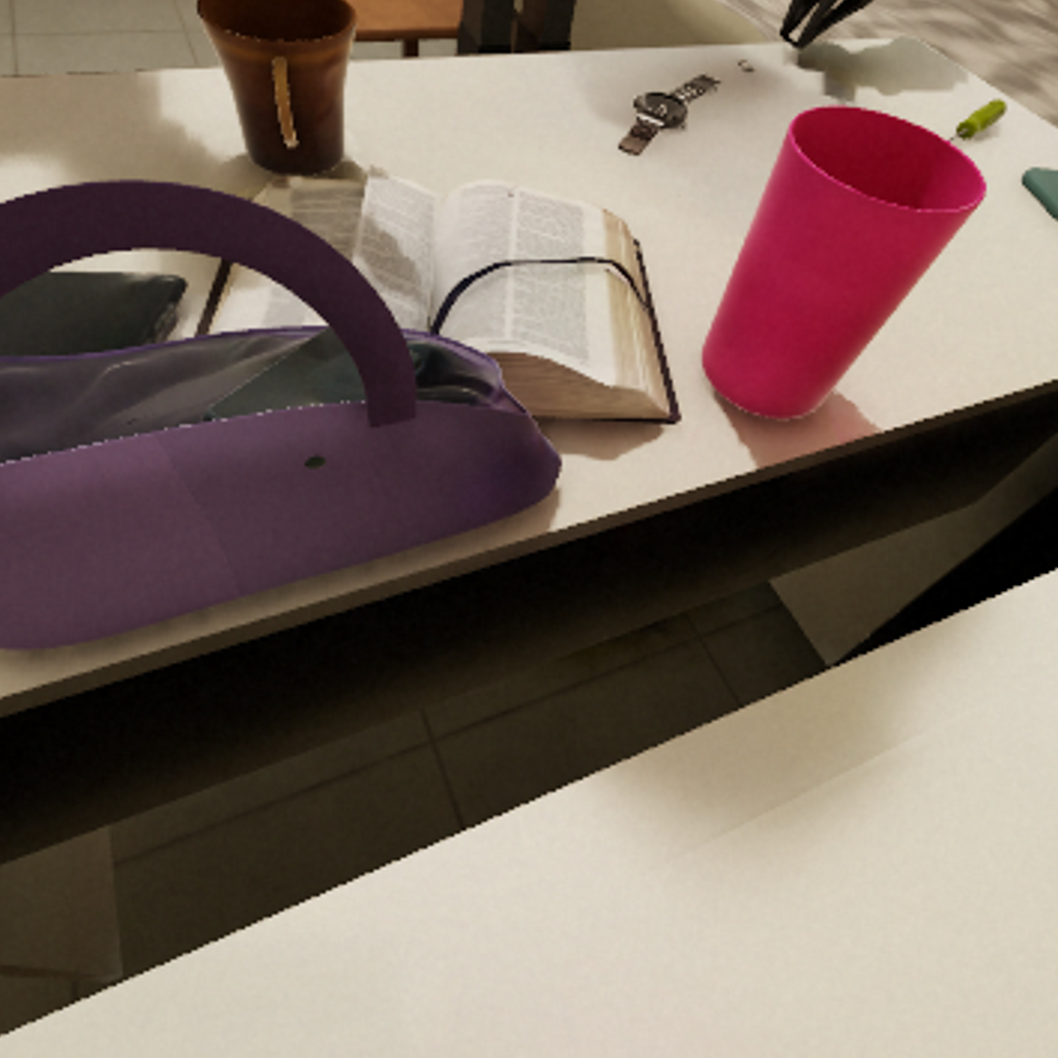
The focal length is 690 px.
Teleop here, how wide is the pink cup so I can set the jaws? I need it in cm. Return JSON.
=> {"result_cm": 8.0}
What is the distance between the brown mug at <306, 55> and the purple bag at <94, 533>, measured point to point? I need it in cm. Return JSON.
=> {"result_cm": 31.9}
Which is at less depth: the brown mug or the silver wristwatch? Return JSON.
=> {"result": "brown mug"}
